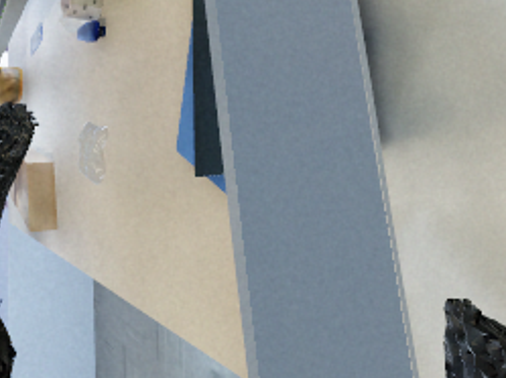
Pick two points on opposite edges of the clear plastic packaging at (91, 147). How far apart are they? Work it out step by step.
Actual size ≈ 9.9 cm
Edge pixels: (90, 180), (93, 124)
Apparent size = √((93 − 90)² + (180 − 124)²) = 56 px
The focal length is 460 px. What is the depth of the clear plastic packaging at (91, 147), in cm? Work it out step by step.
Distance from the camera = focal length × actual size ÷ apparent size = 460 × 9.9 ÷ 56 = 81.3 cm
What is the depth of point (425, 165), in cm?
21.9
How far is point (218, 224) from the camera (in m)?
0.45
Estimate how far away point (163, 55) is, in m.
0.57
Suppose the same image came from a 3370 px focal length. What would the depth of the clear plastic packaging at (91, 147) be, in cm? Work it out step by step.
Distance from the camera = focal length × actual size ÷ apparent size = 3370 × 9.9 ÷ 56 = 595.8 cm
